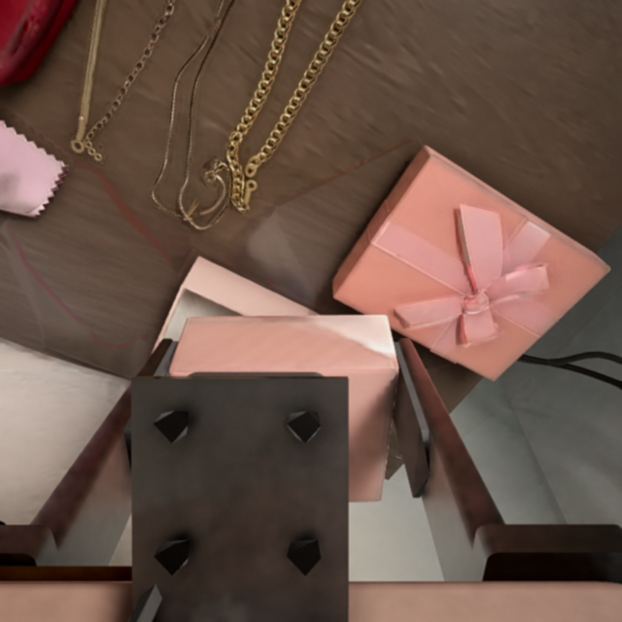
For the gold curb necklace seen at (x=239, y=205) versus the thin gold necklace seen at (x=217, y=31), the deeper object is the gold curb necklace.
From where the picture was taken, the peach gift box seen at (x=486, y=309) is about 20cm away.
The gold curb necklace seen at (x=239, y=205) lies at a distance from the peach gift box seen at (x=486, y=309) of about 12cm.
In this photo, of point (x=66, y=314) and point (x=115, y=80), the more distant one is point (x=66, y=314).
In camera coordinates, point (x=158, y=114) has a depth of 19cm.
